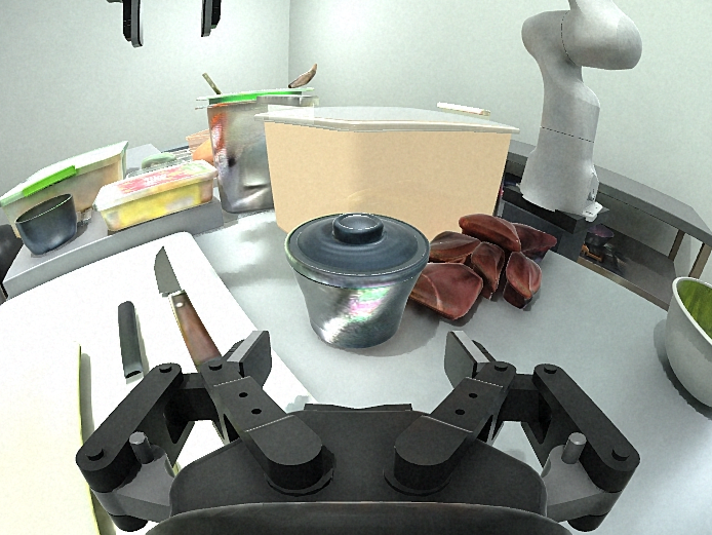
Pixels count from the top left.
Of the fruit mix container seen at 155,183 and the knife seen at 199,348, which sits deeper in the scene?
The fruit mix container
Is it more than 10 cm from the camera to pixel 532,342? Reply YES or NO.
YES
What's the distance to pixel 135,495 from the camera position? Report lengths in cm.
4.5 cm
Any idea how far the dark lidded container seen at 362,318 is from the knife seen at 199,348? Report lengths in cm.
11.5 cm
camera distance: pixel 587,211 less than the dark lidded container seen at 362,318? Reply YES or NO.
NO
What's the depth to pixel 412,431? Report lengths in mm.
58 mm
